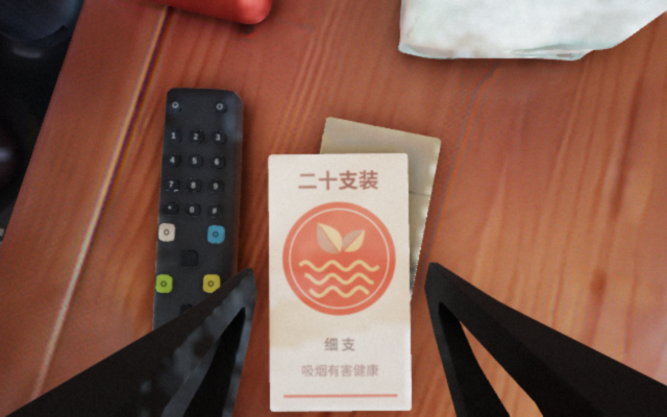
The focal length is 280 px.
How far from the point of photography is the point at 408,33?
13.1 centimetres

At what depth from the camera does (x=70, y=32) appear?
0.18 metres

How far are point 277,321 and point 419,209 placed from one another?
7.5 cm

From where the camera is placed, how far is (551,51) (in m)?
0.14

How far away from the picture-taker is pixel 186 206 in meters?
0.13

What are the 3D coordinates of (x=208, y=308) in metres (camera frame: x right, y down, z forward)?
(-0.035, 0.028, 0.079)

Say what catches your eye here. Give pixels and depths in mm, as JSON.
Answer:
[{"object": "black remote control", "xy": [205, 150], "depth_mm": 134}]

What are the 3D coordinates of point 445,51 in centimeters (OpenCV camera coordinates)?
(5.6, -7.9, 14.3)

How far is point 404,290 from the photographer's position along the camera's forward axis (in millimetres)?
110

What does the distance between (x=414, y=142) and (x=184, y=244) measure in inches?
4.52

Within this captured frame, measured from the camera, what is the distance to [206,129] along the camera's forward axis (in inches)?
5.28

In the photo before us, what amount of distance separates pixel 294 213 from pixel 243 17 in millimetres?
108

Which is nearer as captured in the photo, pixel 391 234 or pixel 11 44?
pixel 391 234

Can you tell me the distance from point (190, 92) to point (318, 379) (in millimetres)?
139

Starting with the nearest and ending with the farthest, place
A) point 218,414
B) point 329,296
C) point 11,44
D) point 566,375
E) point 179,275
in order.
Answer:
point 566,375
point 218,414
point 329,296
point 179,275
point 11,44

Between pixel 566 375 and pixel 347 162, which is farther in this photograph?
pixel 347 162

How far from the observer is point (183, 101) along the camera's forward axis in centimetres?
13.5

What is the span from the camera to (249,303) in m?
0.11
